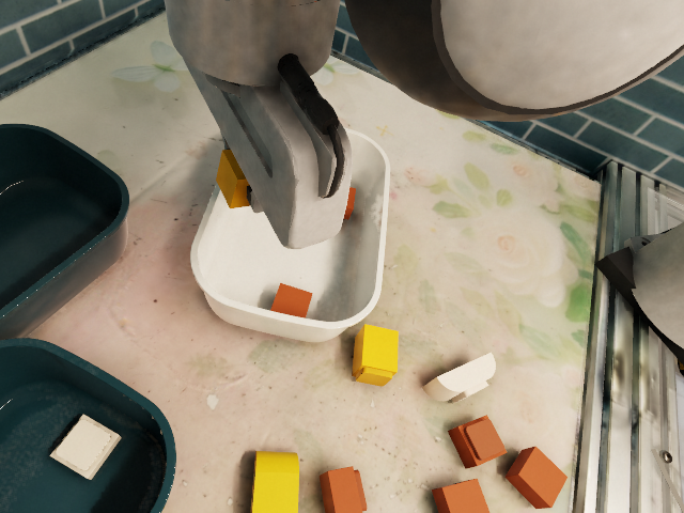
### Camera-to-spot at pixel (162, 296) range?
About 0.368 m.

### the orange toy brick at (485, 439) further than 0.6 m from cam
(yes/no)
no

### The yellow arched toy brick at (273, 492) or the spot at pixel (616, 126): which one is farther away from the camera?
It would be the spot at pixel (616, 126).

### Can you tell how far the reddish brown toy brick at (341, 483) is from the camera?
0.295 m or so.

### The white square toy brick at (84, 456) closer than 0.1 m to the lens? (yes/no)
no

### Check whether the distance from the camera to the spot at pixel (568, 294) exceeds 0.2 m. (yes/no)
yes

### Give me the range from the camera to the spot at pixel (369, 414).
Around 0.359 m.

